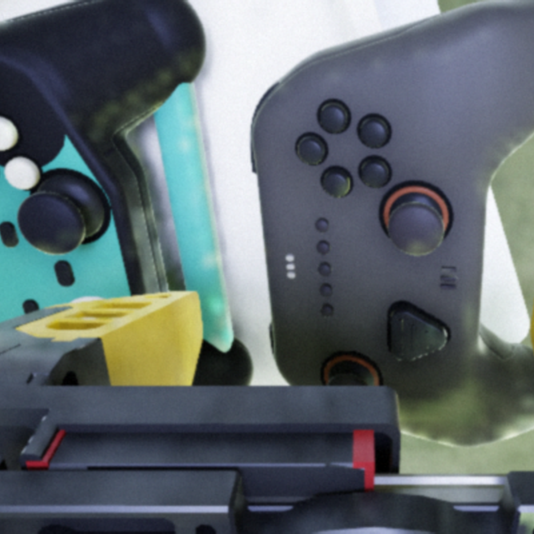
- Which side would I find point (103,116) on relative to my fingers, left or right?
- Left, as far as I can tell.
- Up or down, going by the wrist camera, to point the end effector at point (313,323)?
- Direction: down.
- left shift needed to align gripper with point (313,323)? True or false?
- true
- Please estimate how far the dark grey controller at (374,179) lies ahead of the gripper tips along its pointing axis.
- 2.7 cm or so.
- Operator question: how far should I jog the arm left/right and up/down to center on the dark grey controller at (374,179)?
- Go 0.2 cm right and 2.7 cm up.
